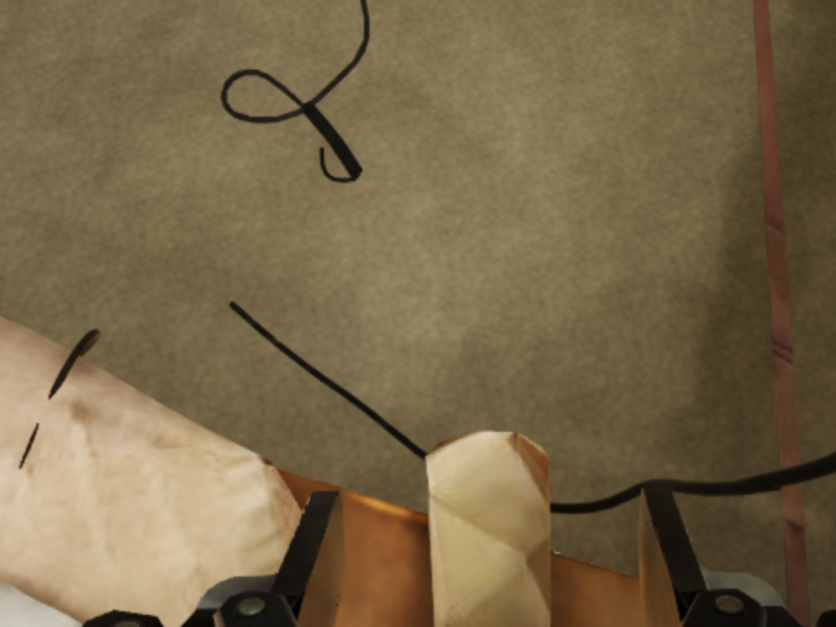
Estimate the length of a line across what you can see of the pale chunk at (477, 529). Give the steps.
True size: about 3.4 cm
Edge pixels: (430, 529), (550, 529)
Size in pixels = 550 - 430 = 120 px
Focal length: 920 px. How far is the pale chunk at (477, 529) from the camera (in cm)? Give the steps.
Depth = focal length * true size / size in pixels = 920 * 3.4 / 120 = 26.1 cm
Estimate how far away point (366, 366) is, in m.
1.130
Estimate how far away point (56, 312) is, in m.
1.160
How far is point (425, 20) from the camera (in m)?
1.347
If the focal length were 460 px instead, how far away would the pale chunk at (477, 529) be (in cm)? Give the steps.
Depth = focal length * true size / size in pixels = 460 * 3.4 / 120 = 13.0 cm
